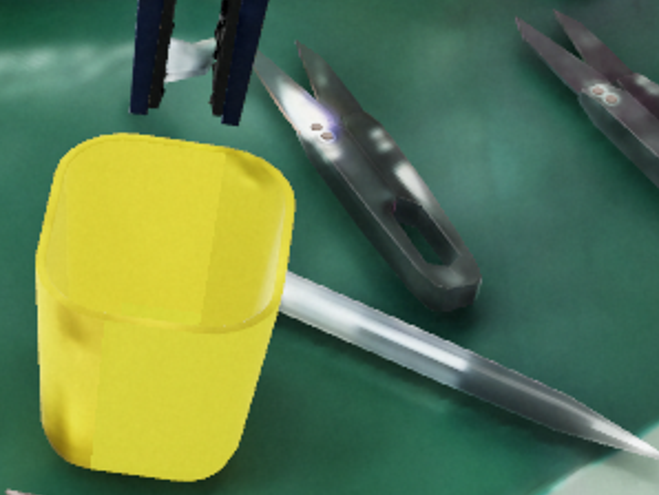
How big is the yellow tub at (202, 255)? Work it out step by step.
True span ≈ 7.6 cm
Edges: (130, 474), (179, 141)
Apparent span = √((179 − 130)² + (474 − 141)²) = 337 px
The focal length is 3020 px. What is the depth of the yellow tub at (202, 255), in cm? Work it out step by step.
Depth = focal length × true span ÷ apparent span = 3020 × 7.6 ÷ 337 = 68.1 cm
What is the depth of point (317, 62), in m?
0.799
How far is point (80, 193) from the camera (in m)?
0.684
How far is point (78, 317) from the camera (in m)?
0.640
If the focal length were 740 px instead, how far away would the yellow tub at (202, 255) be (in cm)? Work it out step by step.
Depth = focal length × true span ÷ apparent span = 740 × 7.6 ÷ 337 = 16.7 cm
